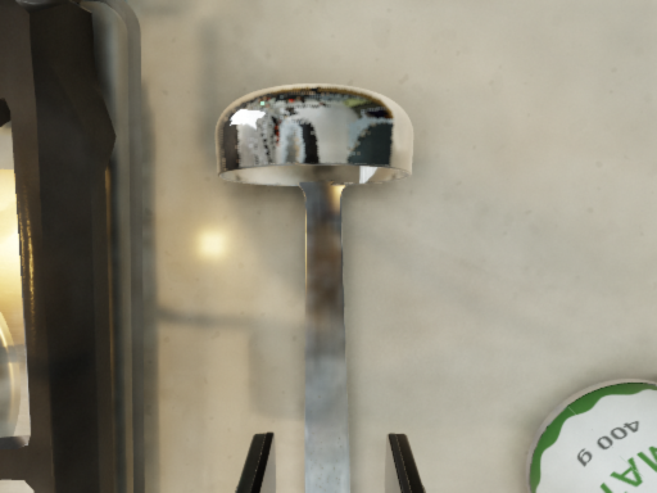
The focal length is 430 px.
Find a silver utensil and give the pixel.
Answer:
(358,129)

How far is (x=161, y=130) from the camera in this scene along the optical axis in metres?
0.154

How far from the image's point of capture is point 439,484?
17.7cm

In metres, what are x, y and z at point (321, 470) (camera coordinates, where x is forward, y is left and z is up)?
(0.172, 0.003, -0.089)

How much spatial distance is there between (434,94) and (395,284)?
70 millimetres

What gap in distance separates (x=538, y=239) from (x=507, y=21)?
78 mm

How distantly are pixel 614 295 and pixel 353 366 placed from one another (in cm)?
10.3

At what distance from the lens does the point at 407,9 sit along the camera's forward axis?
5.82 inches

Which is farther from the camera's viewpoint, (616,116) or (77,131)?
(616,116)

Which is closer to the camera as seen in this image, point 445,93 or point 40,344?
point 40,344

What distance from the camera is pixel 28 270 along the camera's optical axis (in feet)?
0.389

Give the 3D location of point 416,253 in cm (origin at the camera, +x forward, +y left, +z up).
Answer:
(16.1, -3.3, -0.3)

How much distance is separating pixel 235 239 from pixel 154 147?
0.044m

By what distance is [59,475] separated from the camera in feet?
0.424

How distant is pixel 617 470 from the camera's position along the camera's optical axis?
13.5 cm

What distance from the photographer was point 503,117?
154 mm

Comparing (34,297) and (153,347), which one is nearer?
(34,297)

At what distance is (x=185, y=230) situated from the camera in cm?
16.0
